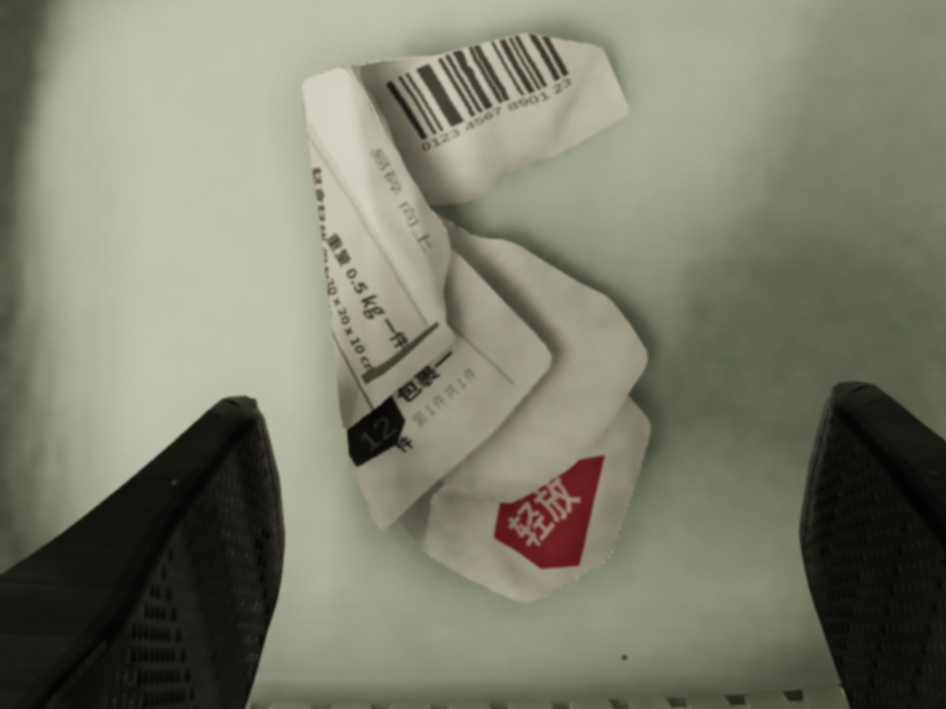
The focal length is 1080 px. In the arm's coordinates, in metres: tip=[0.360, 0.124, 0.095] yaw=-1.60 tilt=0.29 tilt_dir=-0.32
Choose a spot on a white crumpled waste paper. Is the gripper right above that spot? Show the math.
White crumpled waste paper: pixel (521, 409)
Where the gripper would land: (528, 388)
Error right in the picture ~ -0.001 m
Error up in the picture ~ -0.005 m
Picture right, in the arm's axes = (cos(yaw), sin(yaw)) = (cos(-1.60), sin(-1.60)) = (-0.029, -1.000)
Picture up, in the arm's axes = (-sin(yaw), cos(yaw)) = (1.000, -0.029)
Move = error right * picture right + error up * picture up = -0.001 * (-0.029, -1.000) + (-0.005) * (1.000, -0.029) = (-0.005, 0.001) m
Target = tip + move = (0.360, 0.124) + (-0.005, 0.001) = (0.355, 0.125) m
Distance to move = sqrt((-0.005)**2 + 0.001**2) = 0.005 m
Lined up (within 0.02 m)? 0.005 < 0.02, so yes
